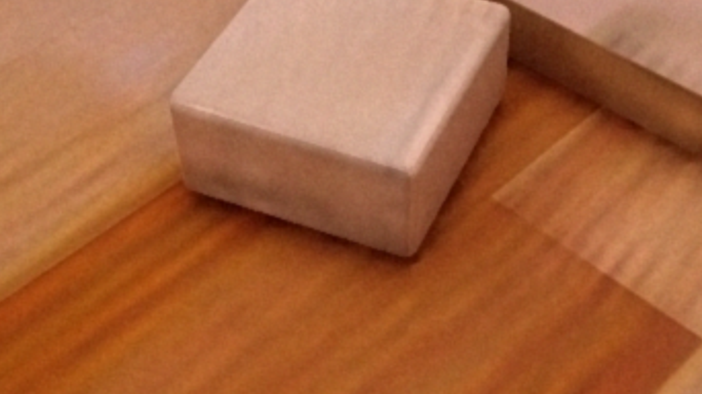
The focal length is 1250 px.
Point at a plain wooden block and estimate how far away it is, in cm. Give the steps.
Position in the image: (341, 74)
Opposite edges: (205, 52), (478, 139)
Size in the image = sqrt((478 - 205)**2 + (139 - 52)**2) = 287 px
Physical size ~ 3.2 cm
Depth = focal length * physical size / size in the image = 1250 * 3.2 / 287 = 13.9 cm
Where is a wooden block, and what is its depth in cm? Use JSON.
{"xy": [567, 27], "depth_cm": 15.1}
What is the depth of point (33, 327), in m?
0.131
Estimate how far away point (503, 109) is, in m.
0.155
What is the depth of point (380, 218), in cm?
13.4
